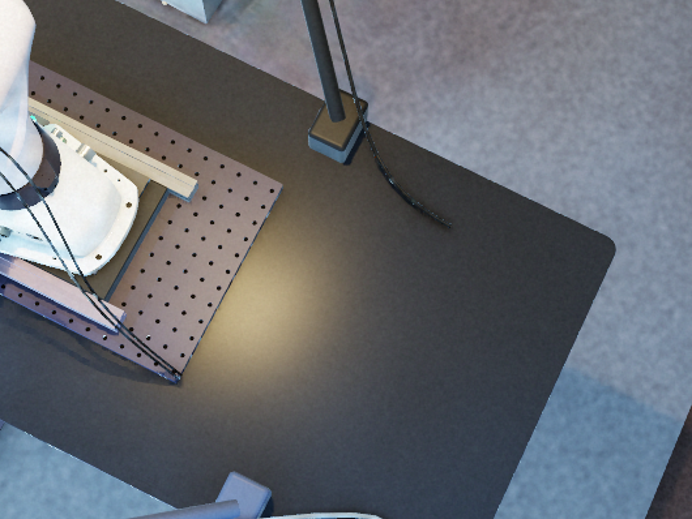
Can you tell me which is farther away, pixel (541, 37) or pixel (141, 14)?
Pixel (541, 37)
How far is pixel (217, 320) from where the picture was taken?
1.65m
Out of pixel (611, 155) and pixel (517, 266), which one is the farther away?
Pixel (611, 155)
How far back from the lens is pixel (485, 264)?
1.68m
What's the distance from my viewpoint to pixel (135, 471)?
1.60m
